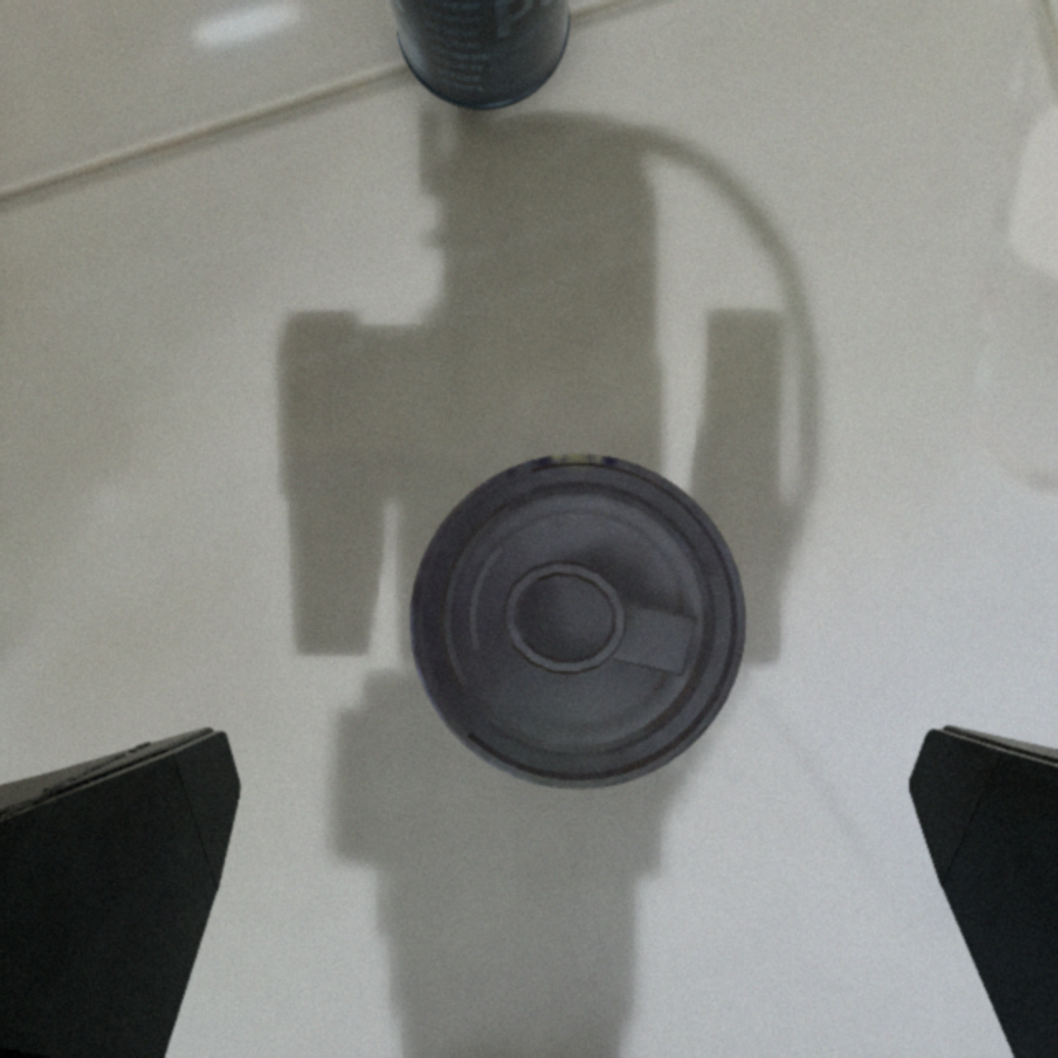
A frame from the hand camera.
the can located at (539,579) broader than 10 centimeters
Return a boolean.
false
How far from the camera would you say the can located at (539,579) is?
approximately 16.8 centimeters
